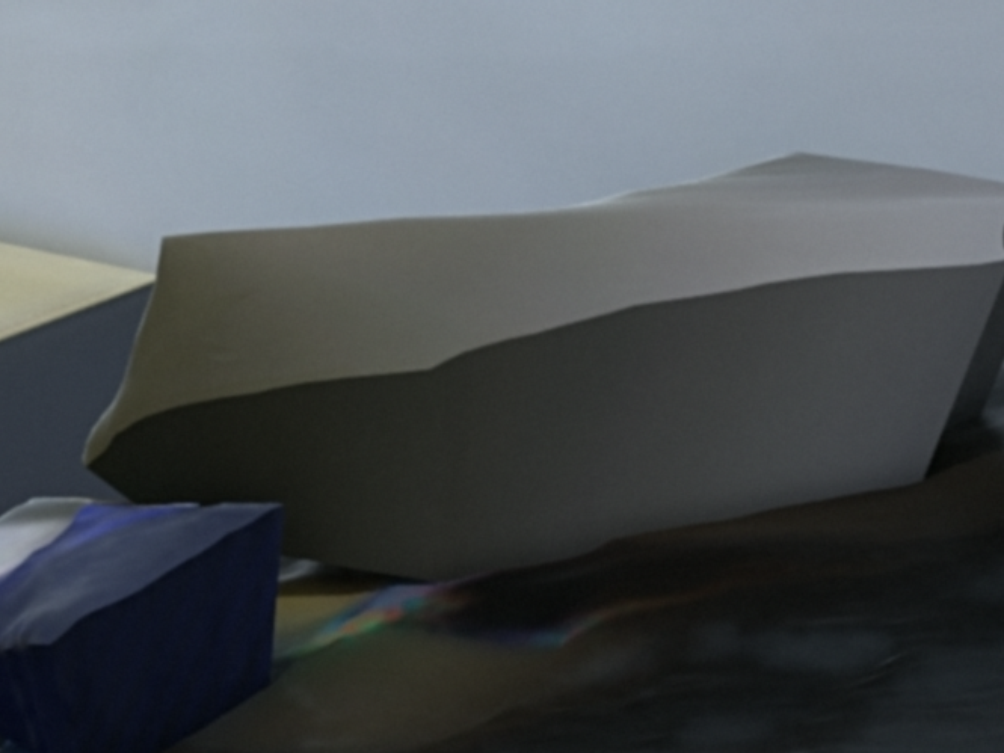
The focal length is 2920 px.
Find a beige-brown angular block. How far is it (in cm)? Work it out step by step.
Location: (520, 412)
Endpoints: (561, 206), (605, 543)
Apparent size = √((605 − 561)² + (543 − 206)²) = 340 px
Physical size ≈ 6.9 cm
Distance = focal length × physical size / apparent size = 2920 × 6.9 / 340 = 59.3 cm
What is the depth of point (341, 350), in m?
0.58
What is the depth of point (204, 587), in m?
0.57
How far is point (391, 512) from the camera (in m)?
0.59
